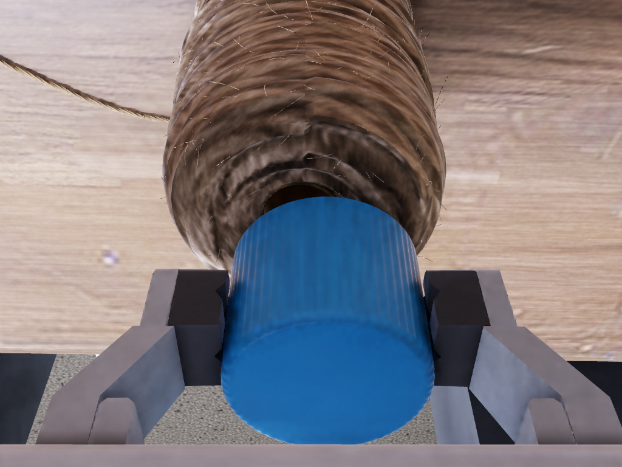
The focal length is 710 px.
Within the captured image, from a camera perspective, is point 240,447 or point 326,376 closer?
point 240,447

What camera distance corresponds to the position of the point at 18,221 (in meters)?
0.295

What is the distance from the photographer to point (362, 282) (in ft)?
0.423

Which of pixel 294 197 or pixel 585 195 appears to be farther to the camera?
pixel 585 195

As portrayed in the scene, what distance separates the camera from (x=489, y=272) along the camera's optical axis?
0.458 ft

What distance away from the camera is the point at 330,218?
0.464ft

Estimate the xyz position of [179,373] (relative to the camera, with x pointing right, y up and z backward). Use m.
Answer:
(-0.025, -0.027, -0.136)

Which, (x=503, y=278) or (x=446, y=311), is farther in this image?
(x=503, y=278)

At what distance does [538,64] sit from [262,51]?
0.445 ft

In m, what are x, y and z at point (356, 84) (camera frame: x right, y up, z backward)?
(0.009, 0.031, -0.145)

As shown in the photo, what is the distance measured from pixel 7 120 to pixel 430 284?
0.193 meters

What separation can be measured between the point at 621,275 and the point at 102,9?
243 mm

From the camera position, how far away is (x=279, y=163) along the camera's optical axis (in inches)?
5.91

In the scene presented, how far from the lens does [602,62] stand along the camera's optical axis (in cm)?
25.0

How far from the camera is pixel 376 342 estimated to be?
0.411 ft

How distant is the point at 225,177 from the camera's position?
153 mm

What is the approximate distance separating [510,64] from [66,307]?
221mm

